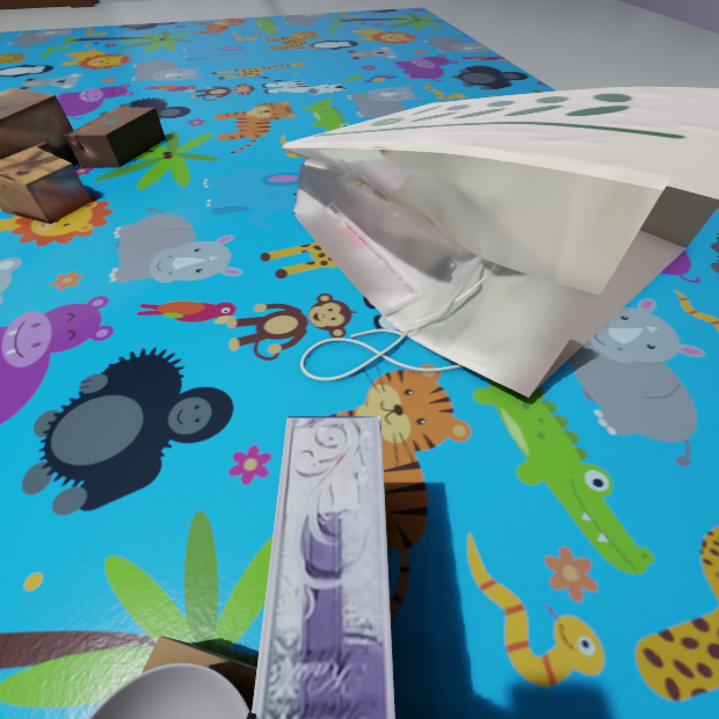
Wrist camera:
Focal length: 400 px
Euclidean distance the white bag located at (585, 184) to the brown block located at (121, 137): 65.9 centimetres
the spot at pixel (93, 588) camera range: 24.9 centimetres
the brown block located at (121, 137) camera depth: 62.7 centimetres
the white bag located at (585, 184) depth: 27.2 centimetres
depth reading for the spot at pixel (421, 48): 107.2 centimetres
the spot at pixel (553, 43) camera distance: 112.4 centimetres
